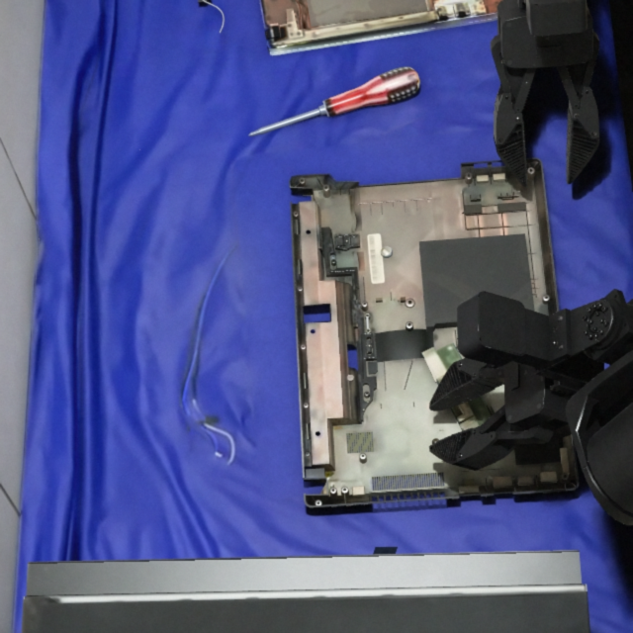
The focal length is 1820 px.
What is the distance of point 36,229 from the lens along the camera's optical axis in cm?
174.4

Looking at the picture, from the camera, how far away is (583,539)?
1600 millimetres

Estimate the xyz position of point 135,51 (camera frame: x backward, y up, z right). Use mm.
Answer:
(-1833, 266, -182)

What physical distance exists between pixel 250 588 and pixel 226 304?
1.256 feet

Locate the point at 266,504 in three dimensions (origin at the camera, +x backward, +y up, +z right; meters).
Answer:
(-1.632, -0.169, -0.045)

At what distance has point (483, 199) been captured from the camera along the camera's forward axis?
5.697ft

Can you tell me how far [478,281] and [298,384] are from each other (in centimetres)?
19.2

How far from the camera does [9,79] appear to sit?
5.412 feet

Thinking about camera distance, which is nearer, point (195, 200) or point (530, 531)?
point (530, 531)

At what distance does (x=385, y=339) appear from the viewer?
66.26 inches

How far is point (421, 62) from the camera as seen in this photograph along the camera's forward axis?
1.809 metres

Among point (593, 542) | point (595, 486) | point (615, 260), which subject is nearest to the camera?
point (595, 486)

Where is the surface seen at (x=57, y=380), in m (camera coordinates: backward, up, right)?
(-1.678, -0.059, -0.238)

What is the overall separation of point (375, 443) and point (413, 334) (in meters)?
0.111

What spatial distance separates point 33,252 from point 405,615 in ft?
1.827

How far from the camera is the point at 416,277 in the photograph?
5.606ft

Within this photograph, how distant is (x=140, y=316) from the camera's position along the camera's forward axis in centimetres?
171.3

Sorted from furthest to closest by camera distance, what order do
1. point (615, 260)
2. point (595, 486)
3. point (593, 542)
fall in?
1. point (615, 260)
2. point (593, 542)
3. point (595, 486)

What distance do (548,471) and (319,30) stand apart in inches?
19.97

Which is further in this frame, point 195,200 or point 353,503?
point 195,200

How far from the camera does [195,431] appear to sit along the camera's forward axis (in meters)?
1.664

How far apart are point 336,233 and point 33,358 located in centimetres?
30.8

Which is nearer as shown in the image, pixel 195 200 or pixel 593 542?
pixel 593 542
